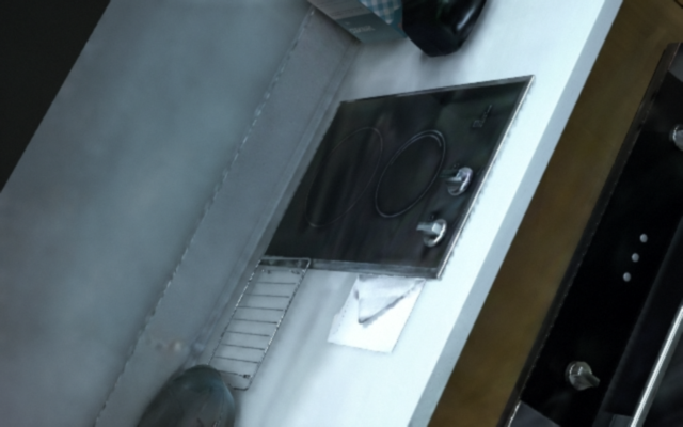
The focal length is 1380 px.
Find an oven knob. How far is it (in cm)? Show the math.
Position in the image: (581, 370)
Opposite edges: (575, 360), (584, 389)
Apparent span = sqrt((584 - 575)**2 + (389 - 360)**2) = 30 px
Real span ~ 4.0 cm
Depth = focal length * real span / apparent span = 1380 * 4.0 / 30 = 184.0 cm
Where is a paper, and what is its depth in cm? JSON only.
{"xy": [385, 322], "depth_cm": 181.8}
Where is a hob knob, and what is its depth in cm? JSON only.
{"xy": [437, 230], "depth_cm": 180.2}
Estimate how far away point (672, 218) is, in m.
1.884
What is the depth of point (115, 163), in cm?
214.5
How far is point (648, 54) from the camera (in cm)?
189.6
